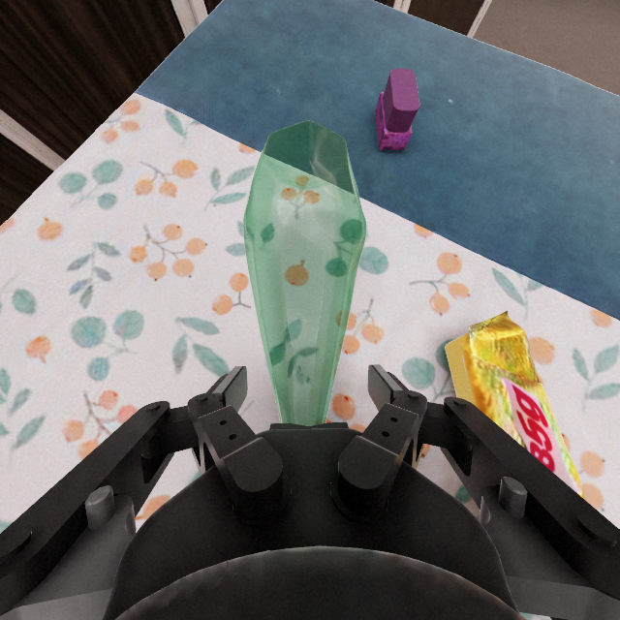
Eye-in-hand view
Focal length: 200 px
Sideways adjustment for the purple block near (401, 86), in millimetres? right by 102
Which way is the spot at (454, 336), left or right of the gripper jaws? right
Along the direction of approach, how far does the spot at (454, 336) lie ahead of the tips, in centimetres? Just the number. 5.5
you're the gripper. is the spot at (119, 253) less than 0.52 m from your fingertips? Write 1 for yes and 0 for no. 1
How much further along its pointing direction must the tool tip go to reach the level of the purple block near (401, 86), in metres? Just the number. 0.105
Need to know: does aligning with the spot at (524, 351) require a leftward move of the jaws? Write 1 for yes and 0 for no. 0
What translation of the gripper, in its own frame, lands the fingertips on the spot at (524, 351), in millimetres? right by 167, up by 14, forward by 6
